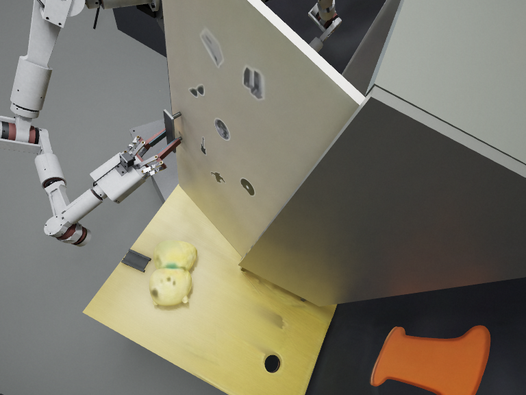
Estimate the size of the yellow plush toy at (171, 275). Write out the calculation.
Physical size ≈ 21.5 cm
Endpoints: (167, 305), (177, 240)
Size in the image = √((177 − 167)² + (305 − 240)²) = 66 px
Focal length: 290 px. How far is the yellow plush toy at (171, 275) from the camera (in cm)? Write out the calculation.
Depth = focal length × physical size / size in the image = 290 × 21.5 / 66 = 94.5 cm
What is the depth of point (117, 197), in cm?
64.2
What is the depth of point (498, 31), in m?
0.356
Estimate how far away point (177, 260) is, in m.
0.984
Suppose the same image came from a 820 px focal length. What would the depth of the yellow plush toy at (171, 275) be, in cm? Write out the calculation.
Depth = focal length × physical size / size in the image = 820 × 21.5 / 66 = 267.1 cm
